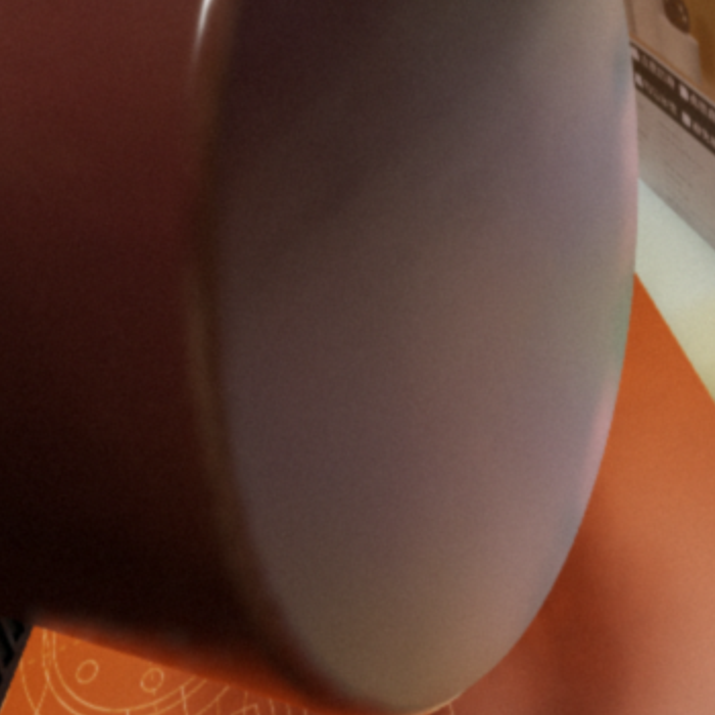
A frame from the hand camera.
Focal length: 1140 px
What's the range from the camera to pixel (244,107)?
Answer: 0.087 m
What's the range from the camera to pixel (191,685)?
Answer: 0.443 m
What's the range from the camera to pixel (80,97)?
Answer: 0.090 m
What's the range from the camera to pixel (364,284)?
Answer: 0.105 m
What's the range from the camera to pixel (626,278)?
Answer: 0.172 m
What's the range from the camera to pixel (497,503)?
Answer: 0.136 m
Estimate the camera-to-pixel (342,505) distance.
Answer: 0.105 m
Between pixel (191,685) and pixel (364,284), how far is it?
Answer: 0.369 m
